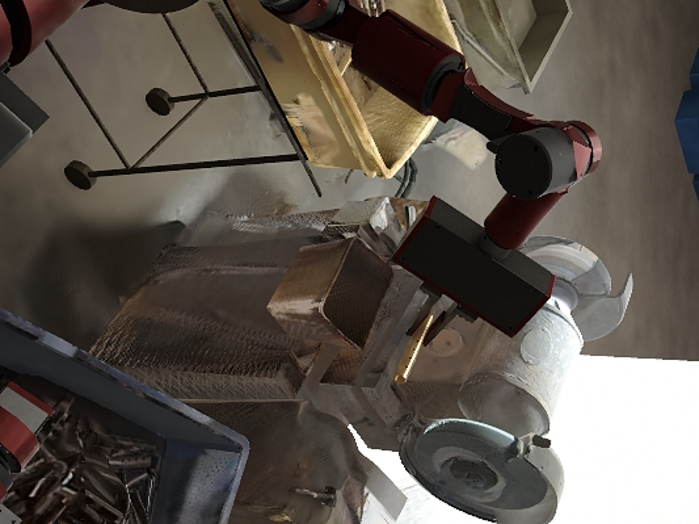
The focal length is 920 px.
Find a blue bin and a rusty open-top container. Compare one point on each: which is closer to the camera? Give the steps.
Blue bin: at (196, 448), depth ≈ 116.9 cm
Rusty open-top container: at (345, 284), depth ≈ 173.0 cm
Depths: 116.9 < 173.0
Closer: blue bin
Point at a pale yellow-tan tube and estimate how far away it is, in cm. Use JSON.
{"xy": [401, 369], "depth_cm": 101.2}
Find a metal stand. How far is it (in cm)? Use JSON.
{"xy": [84, 177], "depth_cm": 187.7}
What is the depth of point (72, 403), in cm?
103.5
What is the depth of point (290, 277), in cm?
167.4
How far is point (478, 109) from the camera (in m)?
0.886
